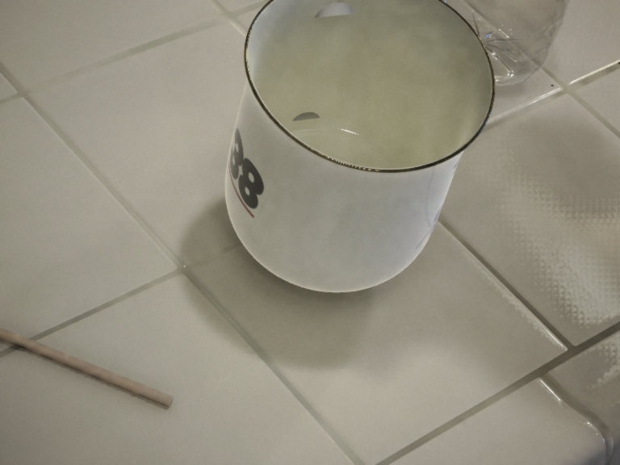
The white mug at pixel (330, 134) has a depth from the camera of 27.5 inches.
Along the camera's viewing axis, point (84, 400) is 24.6 inches out.
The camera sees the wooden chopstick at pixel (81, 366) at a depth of 24.9 inches.
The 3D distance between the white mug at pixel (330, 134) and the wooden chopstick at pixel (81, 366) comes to 5.6 inches.
